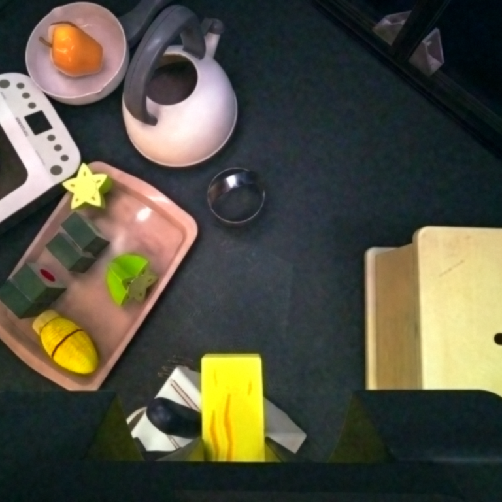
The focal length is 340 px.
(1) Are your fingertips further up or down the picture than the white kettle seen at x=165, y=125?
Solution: Down.
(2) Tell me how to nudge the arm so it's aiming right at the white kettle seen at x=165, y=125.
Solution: Left: 6.1 cm, up: 12.7 cm.
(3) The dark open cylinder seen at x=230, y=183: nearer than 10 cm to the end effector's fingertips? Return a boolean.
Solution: False
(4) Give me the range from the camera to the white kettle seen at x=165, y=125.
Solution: 32.1 cm.
